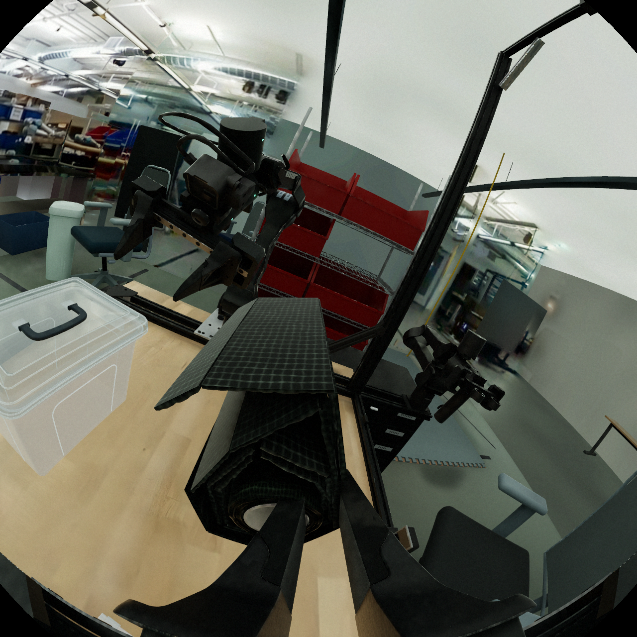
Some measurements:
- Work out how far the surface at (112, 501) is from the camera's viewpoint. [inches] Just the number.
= 9.6
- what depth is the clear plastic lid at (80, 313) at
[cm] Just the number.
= 27.8
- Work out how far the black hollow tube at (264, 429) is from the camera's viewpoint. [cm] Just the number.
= 7.3
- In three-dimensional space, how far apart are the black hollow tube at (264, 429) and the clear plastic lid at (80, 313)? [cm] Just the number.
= 35.8
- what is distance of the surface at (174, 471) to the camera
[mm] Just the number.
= 339
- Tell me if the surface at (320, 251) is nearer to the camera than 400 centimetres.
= Yes.
